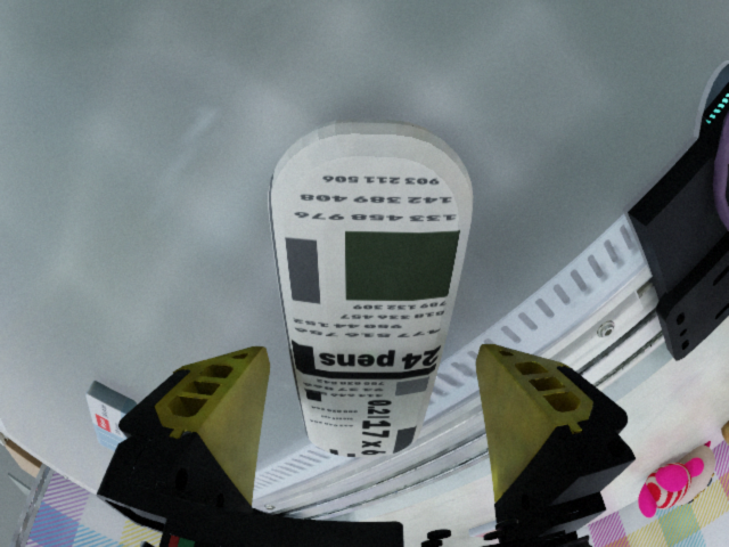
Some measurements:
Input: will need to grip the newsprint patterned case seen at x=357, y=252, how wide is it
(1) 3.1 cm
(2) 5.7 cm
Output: (2) 5.7 cm
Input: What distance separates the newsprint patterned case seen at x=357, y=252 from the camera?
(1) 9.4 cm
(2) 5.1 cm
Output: (1) 9.4 cm
